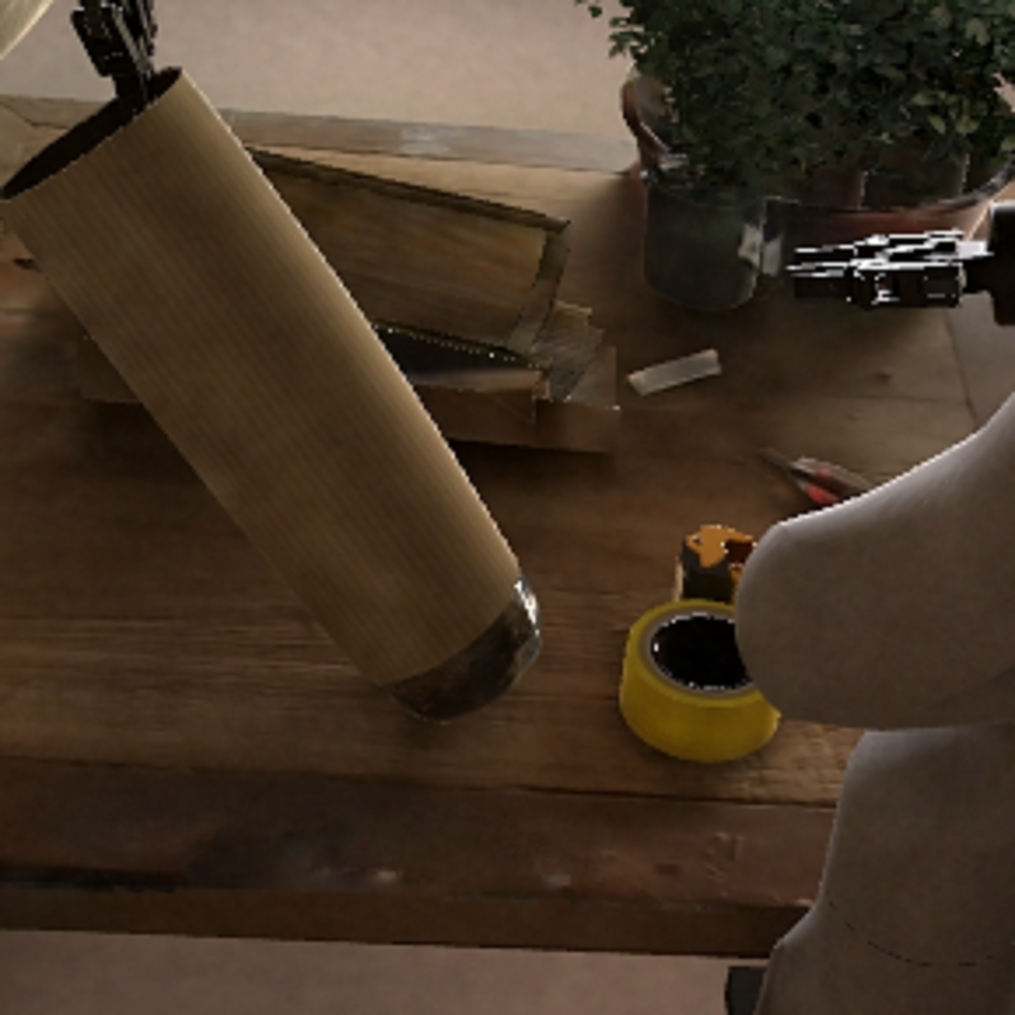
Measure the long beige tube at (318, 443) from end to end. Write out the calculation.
True span ≈ 44.3 cm
Opposite edges: (78, 122), (505, 692)
Apparent span = √((505 − 78)² + (692 − 122)²) = 712 px
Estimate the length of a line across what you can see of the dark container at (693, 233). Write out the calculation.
True span ≈ 9.8 cm
Opposite edges: (644, 227), (759, 243)
Apparent span = √((759 − 644)² + (243 − 227)²) = 116 px
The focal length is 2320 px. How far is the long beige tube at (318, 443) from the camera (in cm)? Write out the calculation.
Depth = focal length × true span ÷ apparent span = 2320 × 44.3 ÷ 712 = 144.3 cm
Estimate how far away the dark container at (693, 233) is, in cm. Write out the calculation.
Depth = focal length × true span ÷ apparent span = 2320 × 9.8 ÷ 116 = 196.0 cm
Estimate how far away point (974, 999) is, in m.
1.209
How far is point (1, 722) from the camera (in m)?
1.492
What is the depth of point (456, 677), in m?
1.468
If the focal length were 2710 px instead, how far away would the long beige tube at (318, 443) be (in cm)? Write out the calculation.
Depth = focal length × true span ÷ apparent span = 2710 × 44.3 ÷ 712 = 168.6 cm
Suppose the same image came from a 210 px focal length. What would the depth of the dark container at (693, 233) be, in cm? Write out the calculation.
Depth = focal length × true span ÷ apparent span = 210 × 9.8 ÷ 116 = 17.7 cm
